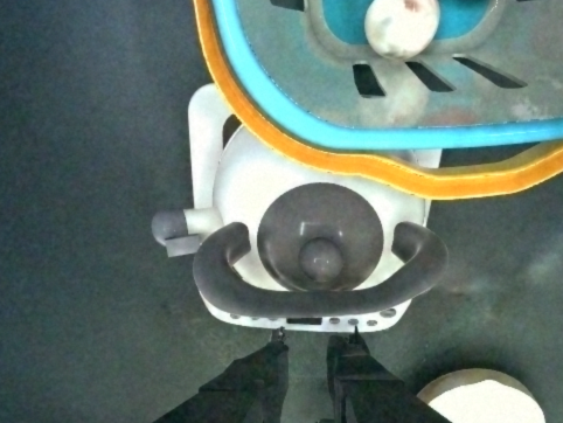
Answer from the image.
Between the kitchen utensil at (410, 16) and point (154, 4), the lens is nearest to the kitchen utensil at (410, 16).
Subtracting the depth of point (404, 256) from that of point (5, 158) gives 4.7 inches.
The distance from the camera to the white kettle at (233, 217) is 7.3 inches.
